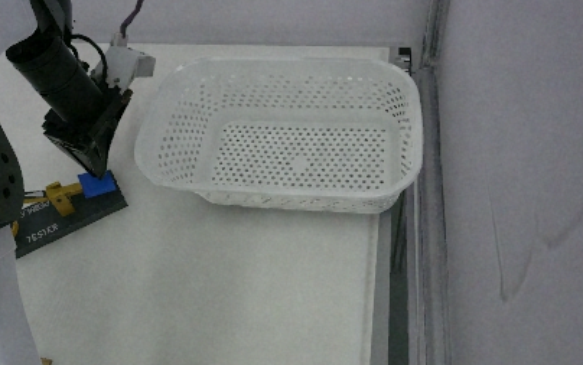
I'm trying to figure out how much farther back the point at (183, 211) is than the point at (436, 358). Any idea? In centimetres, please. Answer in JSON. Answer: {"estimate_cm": 9.9}
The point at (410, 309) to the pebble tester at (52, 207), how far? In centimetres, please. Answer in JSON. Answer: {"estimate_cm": 49.3}
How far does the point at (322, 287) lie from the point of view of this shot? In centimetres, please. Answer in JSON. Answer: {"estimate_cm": 58.4}
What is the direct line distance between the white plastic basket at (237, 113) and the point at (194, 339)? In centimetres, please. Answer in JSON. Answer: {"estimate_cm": 35.0}
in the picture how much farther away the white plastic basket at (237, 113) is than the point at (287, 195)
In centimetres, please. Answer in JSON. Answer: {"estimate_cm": 20.4}
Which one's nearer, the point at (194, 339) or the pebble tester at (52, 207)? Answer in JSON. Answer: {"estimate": "point at (194, 339)"}
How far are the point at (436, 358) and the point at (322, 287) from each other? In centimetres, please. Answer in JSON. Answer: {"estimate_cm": 15.2}
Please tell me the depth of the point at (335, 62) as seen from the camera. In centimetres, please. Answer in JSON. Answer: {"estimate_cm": 69.2}
